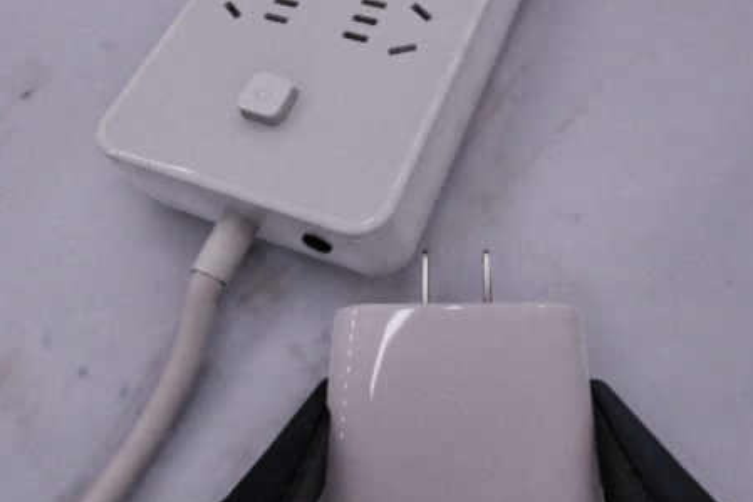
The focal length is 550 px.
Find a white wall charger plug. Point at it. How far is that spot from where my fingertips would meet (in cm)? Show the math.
Where the fingertips would meet: at (458, 407), depth ~ 10.7 cm
White wall charger plug: at (433, 408), depth ~ 9.0 cm
Forward = object depth - fingertip depth = 9.0 - 10.7 = -1.7 cm
Right of the fingertips ~ -0.5 cm
Down from the fingertips ~ -0.5 cm
Total distance = sqrt(forward**2 + right**2 + down**2) = sqrt((-1.7)**2 + (-0.5)**2 + (-0.5)**2) = 1.8 cm
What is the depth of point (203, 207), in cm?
14.8
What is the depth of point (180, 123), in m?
0.14
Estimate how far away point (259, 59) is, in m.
0.15
